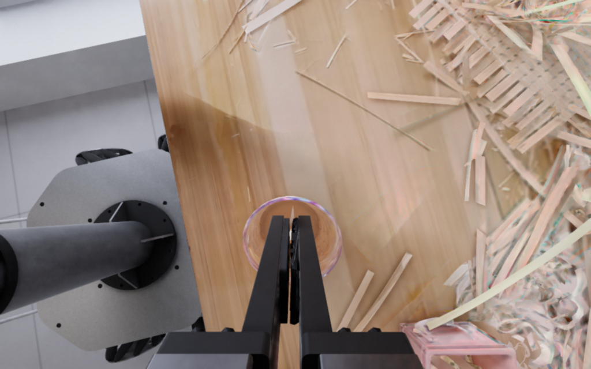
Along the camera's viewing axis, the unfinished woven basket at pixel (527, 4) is 0.326 m out.
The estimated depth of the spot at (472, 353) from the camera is 0.252 m.
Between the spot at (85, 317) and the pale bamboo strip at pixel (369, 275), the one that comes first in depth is the pale bamboo strip at pixel (369, 275).
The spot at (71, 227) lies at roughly 0.510 m from the camera.
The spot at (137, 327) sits 0.716 m from the camera.
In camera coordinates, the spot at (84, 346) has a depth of 0.710 m.
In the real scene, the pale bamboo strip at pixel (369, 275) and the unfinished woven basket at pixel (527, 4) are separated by 0.395 m, point to point.
